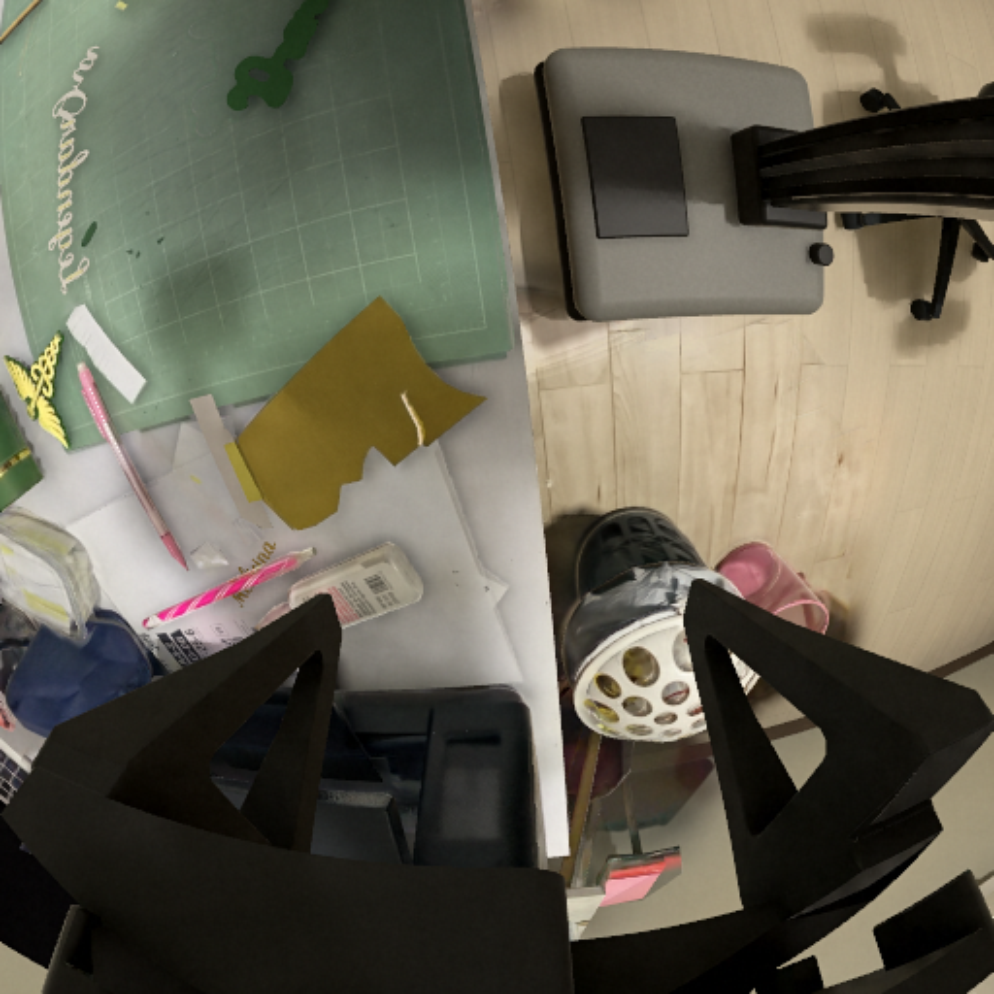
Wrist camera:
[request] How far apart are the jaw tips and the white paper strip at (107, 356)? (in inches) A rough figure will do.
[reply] ~10in
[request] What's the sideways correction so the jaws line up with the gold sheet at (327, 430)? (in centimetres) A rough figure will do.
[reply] 9cm to the left
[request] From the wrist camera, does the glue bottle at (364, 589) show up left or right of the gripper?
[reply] Left
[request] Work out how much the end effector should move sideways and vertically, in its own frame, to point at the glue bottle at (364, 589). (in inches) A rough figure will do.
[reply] 3in to the left and 3in down
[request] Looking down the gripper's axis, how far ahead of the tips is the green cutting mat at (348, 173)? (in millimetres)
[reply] ~129mm
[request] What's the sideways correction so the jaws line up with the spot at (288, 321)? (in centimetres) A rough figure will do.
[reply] 10cm to the left
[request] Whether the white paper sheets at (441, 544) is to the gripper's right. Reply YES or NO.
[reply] NO
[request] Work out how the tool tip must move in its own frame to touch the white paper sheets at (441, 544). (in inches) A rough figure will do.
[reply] 1in to the left, 3in down and 5in forward
